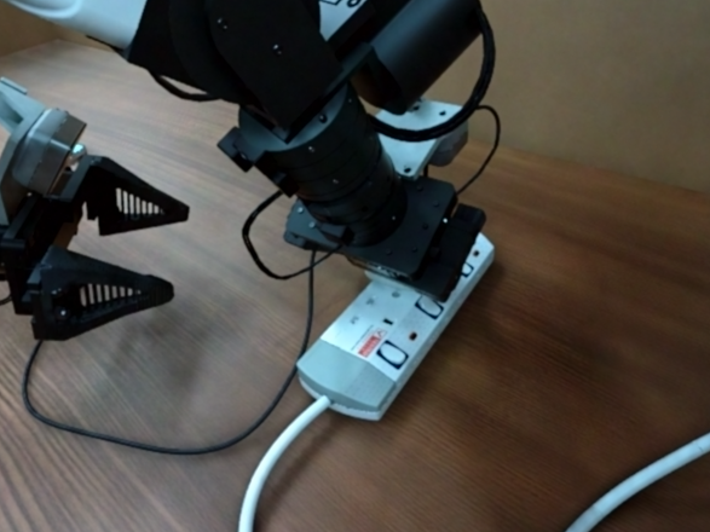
Operator: So how far away from us is the black charger cable at [213, 449] in this picture, in millimeters? Answer in JSON.
Robot: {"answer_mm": 335}
Operator: How far is the black charger cable at [213, 449] located from the white power strip at [371, 335], in millimeters? Answer in JSON.
Robot: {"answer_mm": 131}
Operator: Given the spot at pixel [524, 1] and the spot at pixel [153, 495], return the one closer to the camera. Answer in JSON.
Robot: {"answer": "spot at pixel [153, 495]"}
Operator: What's the distance to the spot at pixel [328, 340] from the camera position, in millimeters? Answer in JSON.
Robot: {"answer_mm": 372}
Operator: Depth to the white power strip at [371, 335], please. (in millimeters) Answer in JSON.
Robot: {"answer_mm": 371}
Operator: closer one? the spot at pixel [556, 484] / the spot at pixel [108, 191]
Answer in JSON.
Robot: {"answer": "spot at pixel [556, 484]"}
Operator: Guess how far the spot at pixel [63, 254] is from the lens. (in millimeters) Answer in JSON.
Robot: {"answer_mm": 312}
